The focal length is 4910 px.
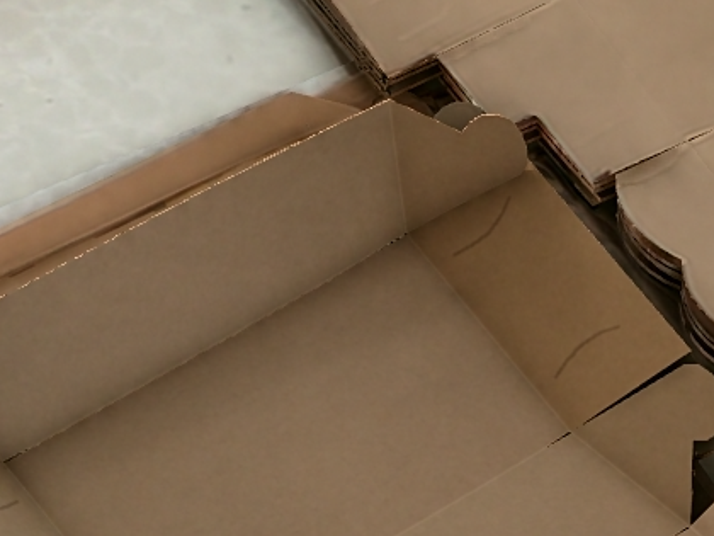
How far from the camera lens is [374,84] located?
1677 millimetres

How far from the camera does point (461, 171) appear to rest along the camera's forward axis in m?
1.604

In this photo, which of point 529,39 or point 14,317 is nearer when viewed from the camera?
point 14,317

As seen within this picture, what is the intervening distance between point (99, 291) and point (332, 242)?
83 millimetres

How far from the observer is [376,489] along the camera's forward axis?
1562mm

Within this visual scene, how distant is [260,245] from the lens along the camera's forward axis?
159.0cm

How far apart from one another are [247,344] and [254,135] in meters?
0.100

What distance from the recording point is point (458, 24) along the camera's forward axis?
5.496 ft

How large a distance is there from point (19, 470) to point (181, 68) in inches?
7.39

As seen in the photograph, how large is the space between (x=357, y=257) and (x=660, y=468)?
0.125 m

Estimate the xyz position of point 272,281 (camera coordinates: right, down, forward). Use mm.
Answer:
(-27, 4, 1594)

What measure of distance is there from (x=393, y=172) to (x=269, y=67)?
0.321 ft

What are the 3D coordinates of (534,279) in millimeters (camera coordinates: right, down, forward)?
(58, 4, 1594)

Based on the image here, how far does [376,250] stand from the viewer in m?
1.610

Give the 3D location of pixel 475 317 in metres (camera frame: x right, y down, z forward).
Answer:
(0.038, 0.016, 1.598)

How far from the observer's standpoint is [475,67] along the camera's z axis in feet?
5.470

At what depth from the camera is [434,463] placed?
1.569 metres

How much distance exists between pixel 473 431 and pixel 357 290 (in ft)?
0.210

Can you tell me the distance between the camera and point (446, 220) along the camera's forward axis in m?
1.610
